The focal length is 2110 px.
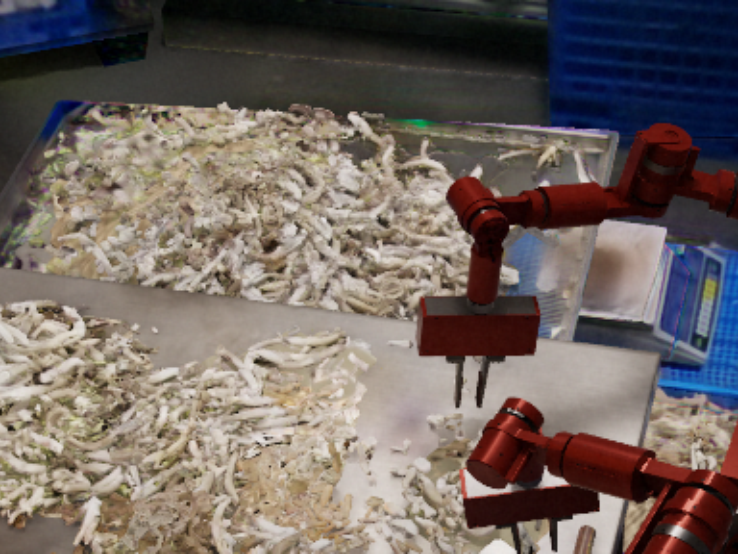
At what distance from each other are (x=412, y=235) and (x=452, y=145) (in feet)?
1.155

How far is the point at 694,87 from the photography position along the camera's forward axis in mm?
4567

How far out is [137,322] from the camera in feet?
10.591

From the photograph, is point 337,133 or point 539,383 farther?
point 337,133

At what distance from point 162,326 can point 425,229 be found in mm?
501

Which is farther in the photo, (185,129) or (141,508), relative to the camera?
(185,129)

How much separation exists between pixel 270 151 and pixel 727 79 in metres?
1.375

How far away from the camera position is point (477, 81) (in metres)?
4.796

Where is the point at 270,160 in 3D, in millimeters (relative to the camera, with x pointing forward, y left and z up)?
(3567, 167, 196)

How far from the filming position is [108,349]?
3.098m

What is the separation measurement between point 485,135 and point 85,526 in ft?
3.611

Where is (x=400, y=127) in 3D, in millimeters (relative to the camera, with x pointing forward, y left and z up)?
(3749, -56, 265)

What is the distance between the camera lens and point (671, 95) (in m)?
4.578

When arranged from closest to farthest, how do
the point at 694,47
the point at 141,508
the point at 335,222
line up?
the point at 141,508 → the point at 335,222 → the point at 694,47

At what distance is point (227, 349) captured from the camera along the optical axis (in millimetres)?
3175

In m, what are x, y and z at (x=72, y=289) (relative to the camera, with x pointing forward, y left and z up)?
(3.290, 0.461, -0.019)

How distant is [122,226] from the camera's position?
3463 mm

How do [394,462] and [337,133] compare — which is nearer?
[394,462]

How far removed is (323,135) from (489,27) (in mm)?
1070

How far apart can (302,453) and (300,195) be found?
57.6 centimetres

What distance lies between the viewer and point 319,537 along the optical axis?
289.7 cm

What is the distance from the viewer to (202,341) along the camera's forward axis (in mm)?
3190

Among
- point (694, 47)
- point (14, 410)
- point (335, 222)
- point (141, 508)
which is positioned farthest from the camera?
point (694, 47)
